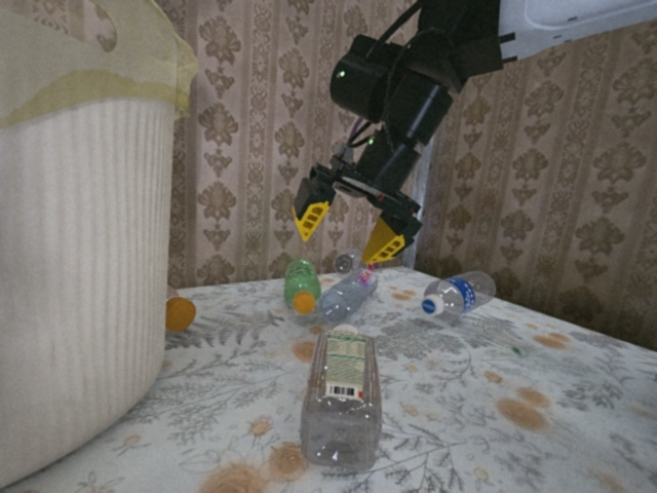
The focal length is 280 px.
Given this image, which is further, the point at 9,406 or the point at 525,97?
the point at 525,97

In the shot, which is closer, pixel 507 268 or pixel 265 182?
pixel 265 182

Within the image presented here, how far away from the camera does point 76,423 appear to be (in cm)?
18.7

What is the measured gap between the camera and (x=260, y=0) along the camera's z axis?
0.499m

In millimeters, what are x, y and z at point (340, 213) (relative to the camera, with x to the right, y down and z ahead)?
(29, -82, 698)

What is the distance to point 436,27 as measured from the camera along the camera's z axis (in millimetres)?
231

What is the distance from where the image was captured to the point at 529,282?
624 mm

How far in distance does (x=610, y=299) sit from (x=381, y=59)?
23.37 inches

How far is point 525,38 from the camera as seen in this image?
228 millimetres

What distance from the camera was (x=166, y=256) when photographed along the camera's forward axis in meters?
0.258

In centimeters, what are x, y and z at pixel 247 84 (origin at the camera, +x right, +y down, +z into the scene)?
(-14.7, -29.5, 51.5)

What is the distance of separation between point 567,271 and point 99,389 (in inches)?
29.25

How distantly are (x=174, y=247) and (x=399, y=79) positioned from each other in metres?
0.439

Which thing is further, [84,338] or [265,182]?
[265,182]

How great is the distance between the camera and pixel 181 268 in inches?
20.17

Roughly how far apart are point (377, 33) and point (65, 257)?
750mm

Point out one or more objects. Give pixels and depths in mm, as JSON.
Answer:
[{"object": "green plastic bottle", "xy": [302, 277], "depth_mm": 435}, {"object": "clear rectangular bottle", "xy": [349, 364], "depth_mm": 220}]

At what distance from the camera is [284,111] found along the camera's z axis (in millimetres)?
565
